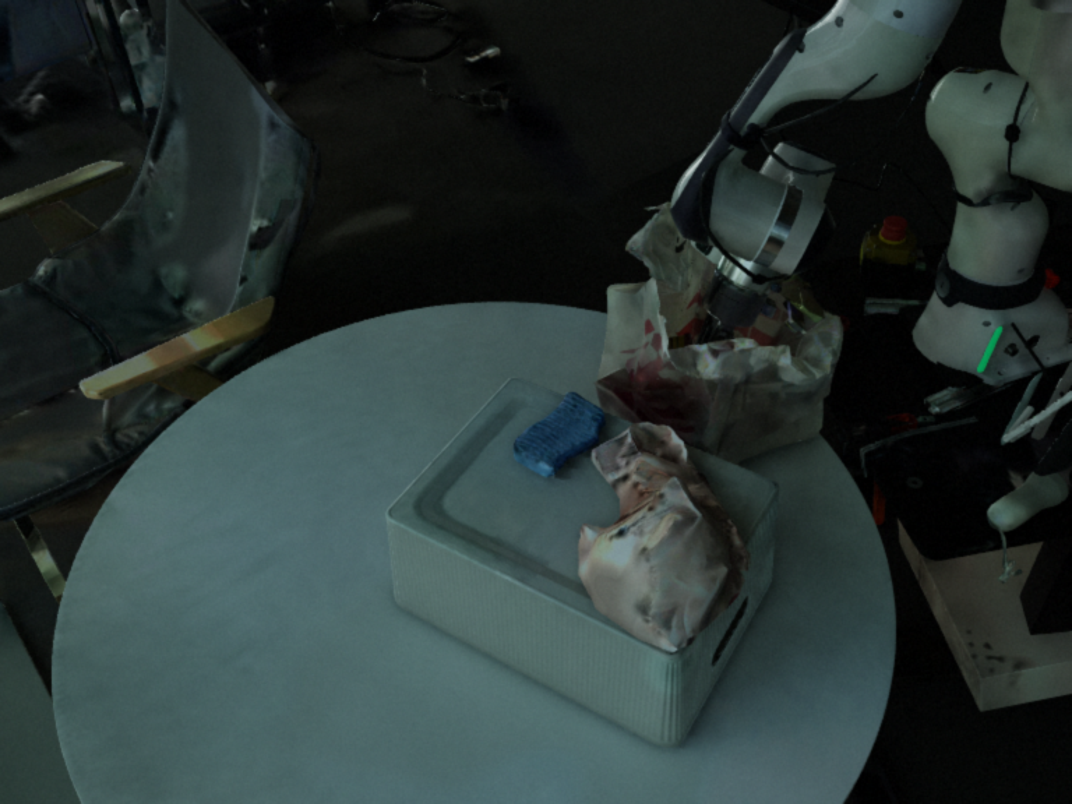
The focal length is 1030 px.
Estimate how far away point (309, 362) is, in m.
1.553
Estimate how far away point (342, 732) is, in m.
1.112
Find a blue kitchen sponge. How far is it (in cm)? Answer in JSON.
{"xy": [572, 419], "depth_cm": 119.9}
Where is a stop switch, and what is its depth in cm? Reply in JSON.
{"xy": [892, 256], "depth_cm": 161.4}
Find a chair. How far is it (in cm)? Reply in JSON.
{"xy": [193, 237], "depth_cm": 223.4}
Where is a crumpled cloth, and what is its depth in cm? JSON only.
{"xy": [693, 564], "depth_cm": 98.7}
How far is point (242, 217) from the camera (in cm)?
206.9
